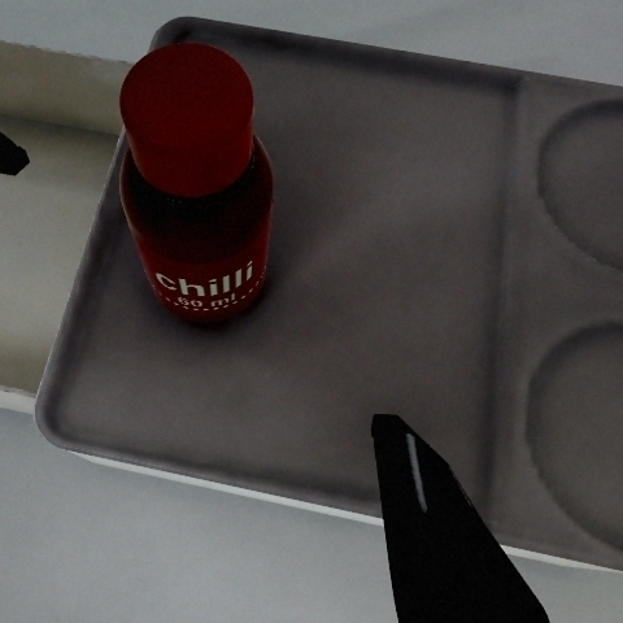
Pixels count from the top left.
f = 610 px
**Question:** How much does the wrist need to advance for the fingertips to be even with the spot at column 196, row 378 (inches)?
**Answer:** To be level with the spot at column 196, row 378, the gripper must still advance 2.9 inches.

**Question:** How much does the wrist need to advance for the fingertips to be even with the spot at column 501, row 434 (inches)?
**Answer:** To be level with the spot at column 501, row 434, the gripper must still advance 2.1 inches.

**Question:** How much does the wrist need to advance for the fingertips to be even with the spot at column 560, row 109 (inches)?
**Answer:** To be level with the spot at column 560, row 109, the gripper must still advance 6.7 inches.

**Question:** Looking at the gripper, is the spot at column 560, row 109 off to its left or its right?
**Answer:** To line up with the spot at column 560, row 109, the gripper must shift right.

**Question:** Is the spot at column 501, row 434 further left than the gripper is?
**Answer:** no

